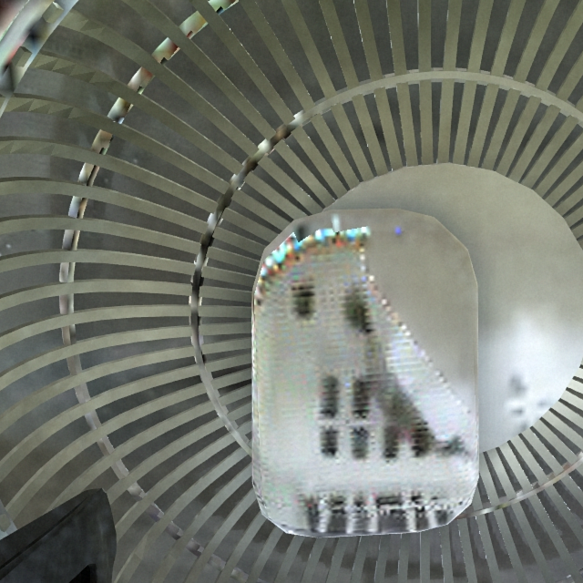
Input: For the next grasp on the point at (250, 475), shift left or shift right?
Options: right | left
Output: left
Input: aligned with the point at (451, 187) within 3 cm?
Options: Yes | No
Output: No
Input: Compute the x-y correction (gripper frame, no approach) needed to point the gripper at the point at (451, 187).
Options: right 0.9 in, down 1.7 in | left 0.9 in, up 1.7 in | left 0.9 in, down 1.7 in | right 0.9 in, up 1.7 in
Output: right 0.9 in, up 1.7 in
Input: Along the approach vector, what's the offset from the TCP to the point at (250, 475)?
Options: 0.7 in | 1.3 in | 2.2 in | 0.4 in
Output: 2.2 in
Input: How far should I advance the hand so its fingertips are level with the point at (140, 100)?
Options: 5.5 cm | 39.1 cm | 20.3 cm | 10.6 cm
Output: 5.5 cm
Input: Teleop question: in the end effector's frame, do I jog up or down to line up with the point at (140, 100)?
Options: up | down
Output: up
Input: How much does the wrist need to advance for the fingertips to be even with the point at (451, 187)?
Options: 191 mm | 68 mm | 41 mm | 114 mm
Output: 68 mm
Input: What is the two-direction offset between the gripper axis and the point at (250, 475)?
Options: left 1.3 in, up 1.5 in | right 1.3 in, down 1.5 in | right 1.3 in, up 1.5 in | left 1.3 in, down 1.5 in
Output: left 1.3 in, down 1.5 in
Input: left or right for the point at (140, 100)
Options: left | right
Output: left
